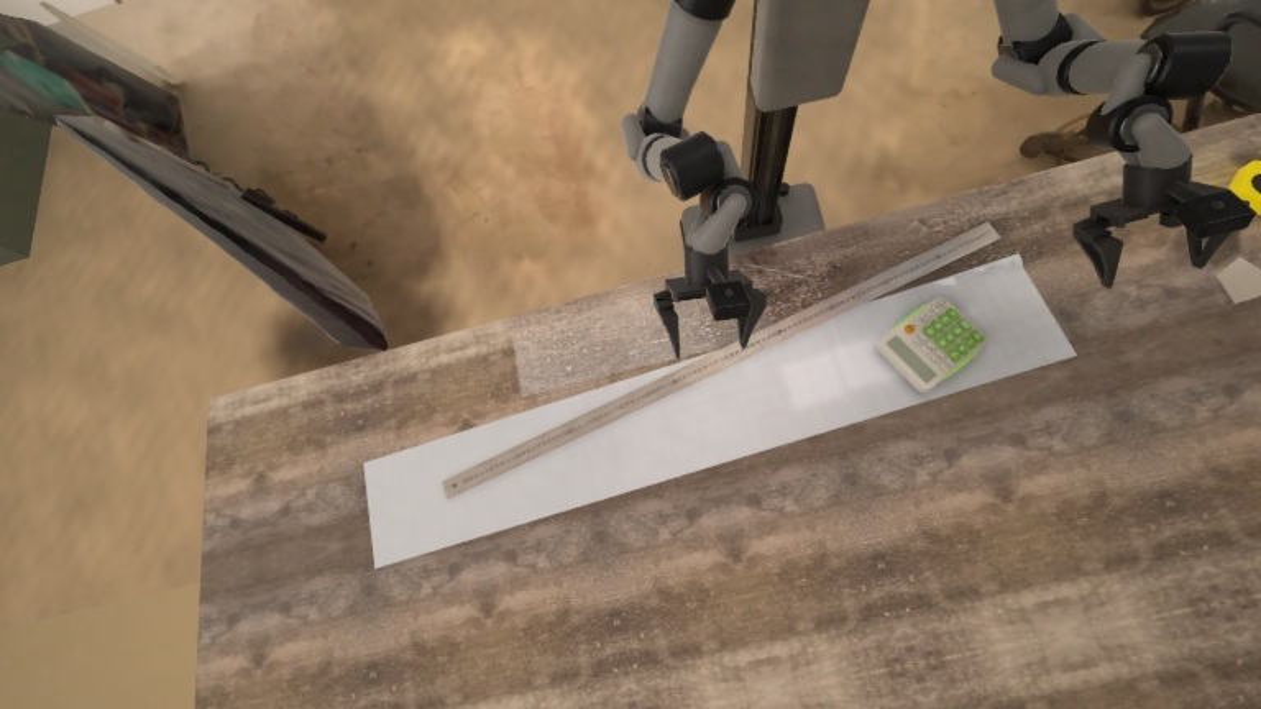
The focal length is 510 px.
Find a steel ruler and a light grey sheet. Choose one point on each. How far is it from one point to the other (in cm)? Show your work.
Steel ruler: at (710, 368), depth ~ 88.6 cm
Light grey sheet: at (713, 422), depth ~ 86.1 cm
Difference in the image plane ~ 9.0 cm
Depth difference = 88.6 - 86.1 = 2.5 cm
Total distance = sqrt(difference in the image plane**2 + depth difference**2) = sqrt(9.0**2 + 2.5**2) = 9.3 cm
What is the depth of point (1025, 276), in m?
0.85
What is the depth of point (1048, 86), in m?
0.73
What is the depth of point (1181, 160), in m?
0.56
